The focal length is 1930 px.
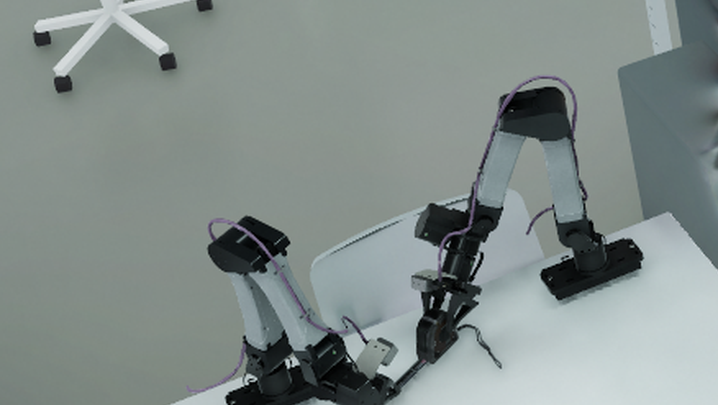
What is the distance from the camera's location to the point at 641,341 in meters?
3.627

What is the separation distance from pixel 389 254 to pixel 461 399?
385mm

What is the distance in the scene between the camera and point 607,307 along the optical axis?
373.0 centimetres

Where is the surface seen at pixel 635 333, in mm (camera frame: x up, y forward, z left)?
(-249, 3650, -525)

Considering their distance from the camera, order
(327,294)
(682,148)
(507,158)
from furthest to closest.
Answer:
(682,148), (327,294), (507,158)

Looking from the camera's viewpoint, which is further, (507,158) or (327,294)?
(327,294)

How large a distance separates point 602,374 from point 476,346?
27.4 cm

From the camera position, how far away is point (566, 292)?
3750mm

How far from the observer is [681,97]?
15.100 ft

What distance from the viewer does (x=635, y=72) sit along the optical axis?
186.44 inches

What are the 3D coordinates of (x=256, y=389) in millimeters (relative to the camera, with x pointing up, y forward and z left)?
(-359, 3706, 197)

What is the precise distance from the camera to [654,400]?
3.491m

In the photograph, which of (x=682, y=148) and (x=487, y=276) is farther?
(x=682, y=148)

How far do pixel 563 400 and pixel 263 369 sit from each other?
1.842ft

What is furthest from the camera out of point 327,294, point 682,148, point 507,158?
point 682,148

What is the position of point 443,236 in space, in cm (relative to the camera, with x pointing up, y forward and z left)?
(-6.6, 369.2, -16.2)

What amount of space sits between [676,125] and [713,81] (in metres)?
0.180

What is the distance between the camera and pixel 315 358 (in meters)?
3.448

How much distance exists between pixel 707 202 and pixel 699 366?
96.6 centimetres

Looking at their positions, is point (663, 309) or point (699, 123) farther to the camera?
point (699, 123)

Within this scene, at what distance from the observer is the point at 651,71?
4721mm

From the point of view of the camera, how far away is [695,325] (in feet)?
11.905

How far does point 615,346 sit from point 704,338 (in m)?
0.167
